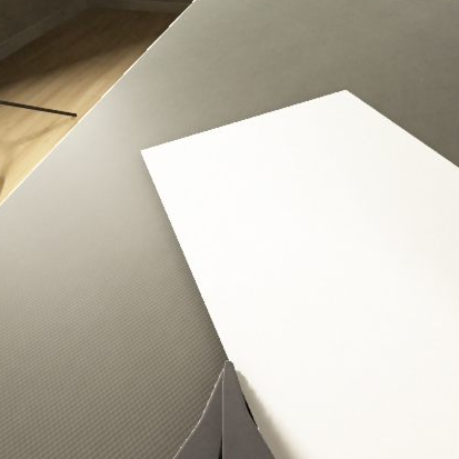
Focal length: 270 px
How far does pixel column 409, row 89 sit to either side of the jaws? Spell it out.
right: one hundred seventy-nine millimetres

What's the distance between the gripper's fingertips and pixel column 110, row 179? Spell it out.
one hundred fifty-one millimetres

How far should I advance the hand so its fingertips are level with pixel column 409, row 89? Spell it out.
one hundred ninety-six millimetres

